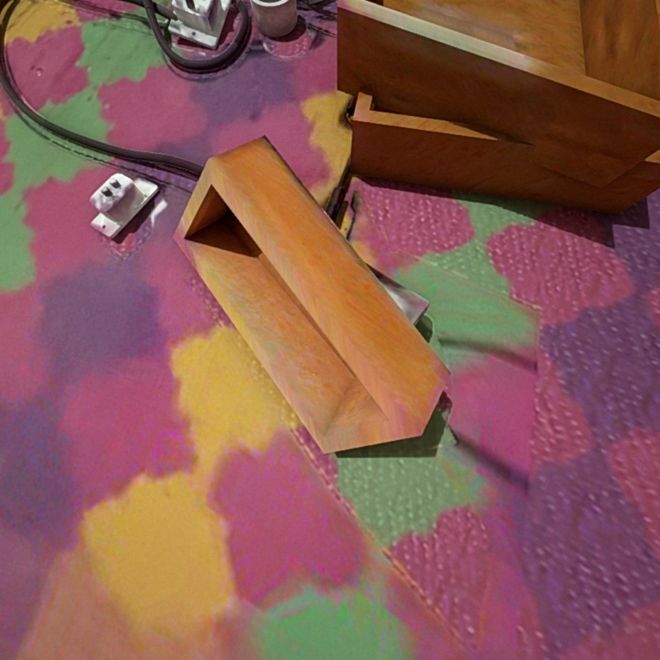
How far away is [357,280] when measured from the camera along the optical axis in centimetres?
14.2

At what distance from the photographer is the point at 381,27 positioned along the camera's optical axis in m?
0.149

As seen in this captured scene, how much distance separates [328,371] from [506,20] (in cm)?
27.5

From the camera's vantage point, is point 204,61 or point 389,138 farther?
point 204,61

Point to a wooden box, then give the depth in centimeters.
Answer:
(362, 377), 12.3 centimeters

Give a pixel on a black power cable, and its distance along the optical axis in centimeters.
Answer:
(244,28), 25.0 centimeters

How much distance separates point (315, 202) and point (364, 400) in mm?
118

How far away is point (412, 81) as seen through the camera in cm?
16.7

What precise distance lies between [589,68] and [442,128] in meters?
0.109

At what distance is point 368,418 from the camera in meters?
0.135

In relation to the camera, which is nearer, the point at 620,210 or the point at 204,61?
the point at 620,210

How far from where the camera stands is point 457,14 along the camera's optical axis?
7.53 inches

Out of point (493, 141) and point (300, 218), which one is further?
point (493, 141)

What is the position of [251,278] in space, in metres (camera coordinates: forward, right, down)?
(0.190, -0.055, -0.037)

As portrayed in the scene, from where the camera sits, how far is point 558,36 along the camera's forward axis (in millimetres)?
187

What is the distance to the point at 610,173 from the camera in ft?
0.550

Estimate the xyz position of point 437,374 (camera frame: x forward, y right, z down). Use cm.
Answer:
(13.4, 5.3, 2.2)

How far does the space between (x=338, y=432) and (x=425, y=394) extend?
0.174ft

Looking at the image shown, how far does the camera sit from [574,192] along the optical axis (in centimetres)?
19.9
